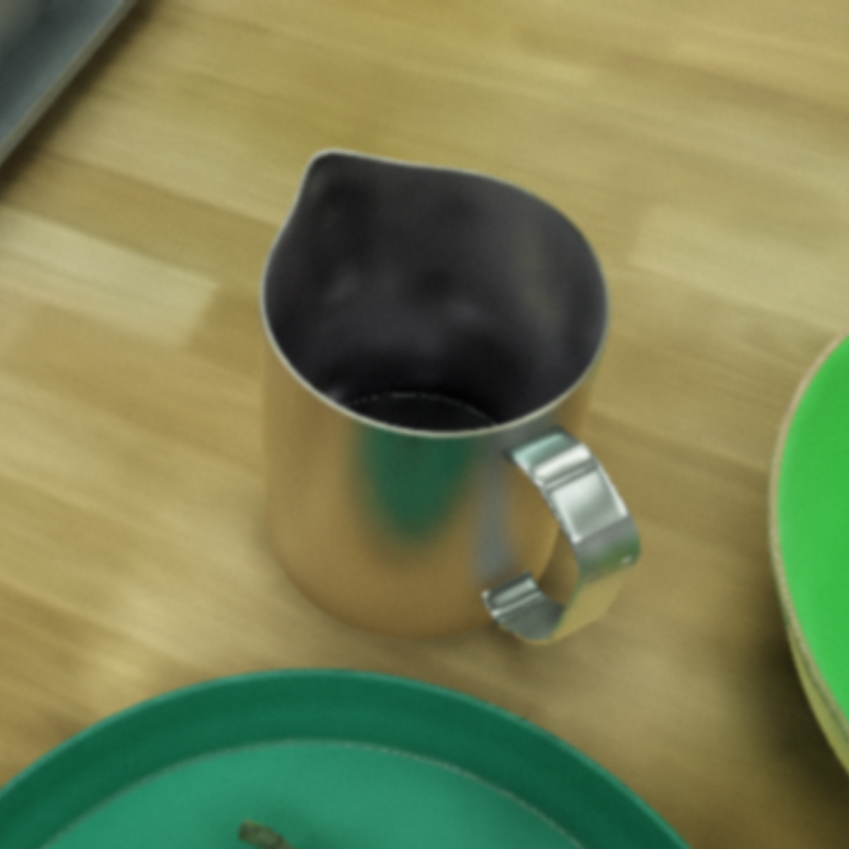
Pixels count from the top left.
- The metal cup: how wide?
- Approx. 6.6 centimeters.
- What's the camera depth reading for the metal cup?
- Approx. 32.2 centimeters.
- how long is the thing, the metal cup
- Approx. 10.6 centimeters.
